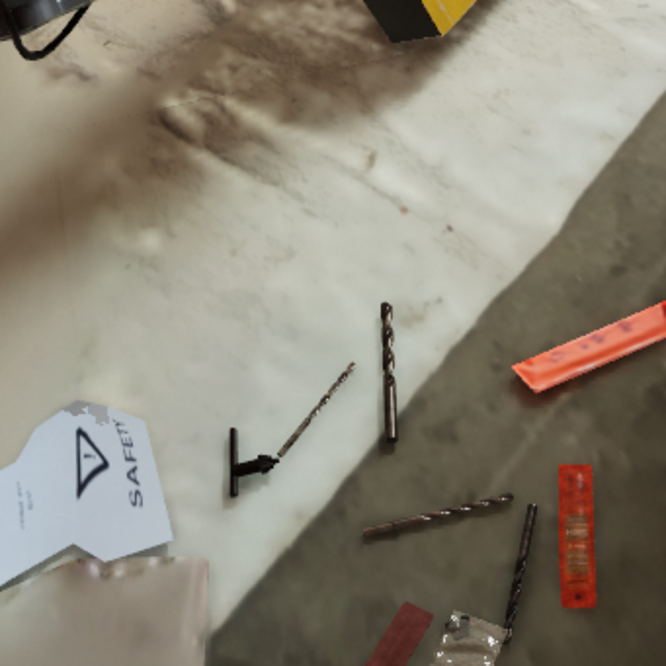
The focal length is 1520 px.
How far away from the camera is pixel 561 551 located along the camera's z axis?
101.3 centimetres

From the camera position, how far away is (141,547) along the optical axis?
3.466 feet

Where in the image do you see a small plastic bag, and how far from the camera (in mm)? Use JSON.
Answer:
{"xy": [461, 663], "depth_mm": 973}

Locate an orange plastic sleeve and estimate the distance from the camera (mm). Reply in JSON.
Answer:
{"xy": [557, 358], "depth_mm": 1093}

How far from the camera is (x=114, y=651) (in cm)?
101.9

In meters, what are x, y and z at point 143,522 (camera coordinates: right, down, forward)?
(-0.132, 0.132, 1.069)

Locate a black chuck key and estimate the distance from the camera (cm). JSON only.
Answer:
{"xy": [245, 469], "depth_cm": 107.5}

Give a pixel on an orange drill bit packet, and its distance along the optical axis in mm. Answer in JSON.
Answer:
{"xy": [579, 565], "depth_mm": 1005}

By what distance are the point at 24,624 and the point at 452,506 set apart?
30.0cm

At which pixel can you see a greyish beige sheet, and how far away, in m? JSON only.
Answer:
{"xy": [86, 659], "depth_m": 1.019}

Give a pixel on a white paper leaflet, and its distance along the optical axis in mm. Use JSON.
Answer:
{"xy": [104, 504], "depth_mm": 1082}

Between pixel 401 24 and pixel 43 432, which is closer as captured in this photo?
pixel 43 432

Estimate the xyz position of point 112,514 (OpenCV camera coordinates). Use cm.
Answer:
(-15.5, 12.8, 107.7)

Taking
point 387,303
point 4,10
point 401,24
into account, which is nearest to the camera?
point 4,10

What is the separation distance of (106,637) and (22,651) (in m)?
0.057

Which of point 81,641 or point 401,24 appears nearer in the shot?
point 81,641

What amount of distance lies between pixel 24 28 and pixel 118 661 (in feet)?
1.410

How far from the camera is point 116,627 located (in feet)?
3.375

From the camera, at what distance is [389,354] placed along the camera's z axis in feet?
3.663

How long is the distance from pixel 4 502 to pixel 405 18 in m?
0.510

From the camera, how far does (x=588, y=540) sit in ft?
3.332

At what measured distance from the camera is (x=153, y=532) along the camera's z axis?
3.486 feet

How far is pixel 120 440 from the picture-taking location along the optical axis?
1111mm
